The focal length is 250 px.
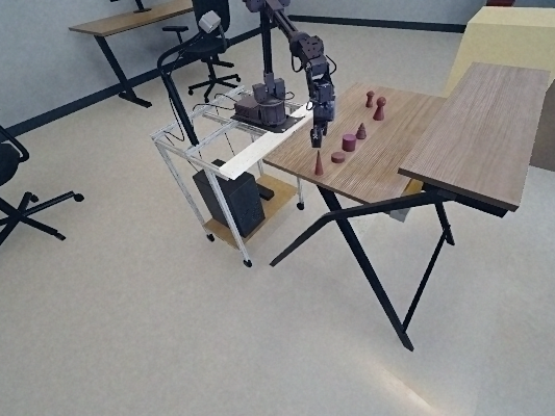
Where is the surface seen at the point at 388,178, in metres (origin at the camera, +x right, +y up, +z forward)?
(0.294, 0.079, 0.650)

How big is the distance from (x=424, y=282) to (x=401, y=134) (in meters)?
0.659

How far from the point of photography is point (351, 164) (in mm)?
707

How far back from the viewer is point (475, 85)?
0.671m

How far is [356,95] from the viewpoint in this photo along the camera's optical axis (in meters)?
0.992

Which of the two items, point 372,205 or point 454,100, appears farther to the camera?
point 454,100

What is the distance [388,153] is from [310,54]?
0.373 metres

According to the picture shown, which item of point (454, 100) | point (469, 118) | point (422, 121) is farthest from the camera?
point (422, 121)

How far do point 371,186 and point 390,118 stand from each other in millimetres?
362

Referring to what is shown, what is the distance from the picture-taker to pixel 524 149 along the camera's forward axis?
47.4 cm

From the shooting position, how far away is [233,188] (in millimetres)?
1082

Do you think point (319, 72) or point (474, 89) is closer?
point (319, 72)

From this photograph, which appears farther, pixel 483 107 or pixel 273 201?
pixel 273 201

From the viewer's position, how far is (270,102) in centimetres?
84.6

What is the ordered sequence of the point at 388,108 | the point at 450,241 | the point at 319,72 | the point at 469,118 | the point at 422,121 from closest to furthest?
the point at 319,72 < the point at 469,118 < the point at 422,121 < the point at 388,108 < the point at 450,241

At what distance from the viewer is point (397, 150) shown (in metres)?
0.724

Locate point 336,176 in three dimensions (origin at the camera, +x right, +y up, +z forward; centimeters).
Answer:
(16.2, 8.8, 68.3)

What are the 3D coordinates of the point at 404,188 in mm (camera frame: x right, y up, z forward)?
(317, 49, 611)

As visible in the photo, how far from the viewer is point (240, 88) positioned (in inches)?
47.36

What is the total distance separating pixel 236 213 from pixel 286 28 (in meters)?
0.750

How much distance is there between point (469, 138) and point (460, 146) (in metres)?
0.037

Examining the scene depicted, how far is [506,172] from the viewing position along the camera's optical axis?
0.440m

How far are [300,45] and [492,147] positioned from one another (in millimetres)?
447
